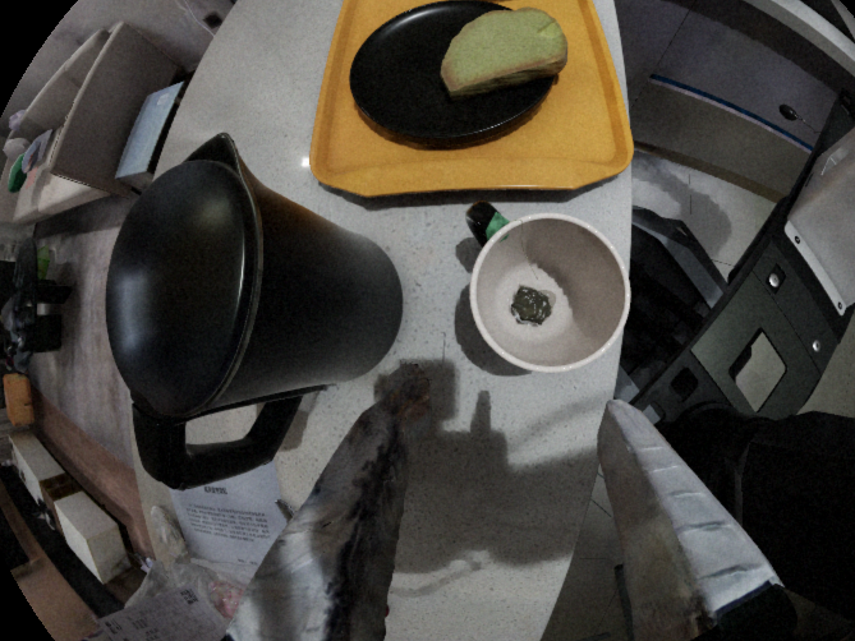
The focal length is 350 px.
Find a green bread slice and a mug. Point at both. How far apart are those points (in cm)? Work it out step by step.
Green bread slice: pixel (534, 54), depth ≈ 23.3 cm
Mug: pixel (561, 299), depth ≈ 26.8 cm
Gap across the image ≈ 21.9 cm
Depth gap = 26.8 − 23.3 = 3.5 cm
Distance = √(gap across the image² + depth gap²) = √(21.9² + 3.5²) = 22.2 cm
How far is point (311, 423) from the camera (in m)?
0.300
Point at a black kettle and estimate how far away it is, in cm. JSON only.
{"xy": [289, 282], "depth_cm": 13.2}
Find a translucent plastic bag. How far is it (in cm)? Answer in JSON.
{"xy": [184, 575], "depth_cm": 27.5}
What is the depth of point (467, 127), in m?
0.266
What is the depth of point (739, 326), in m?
0.248
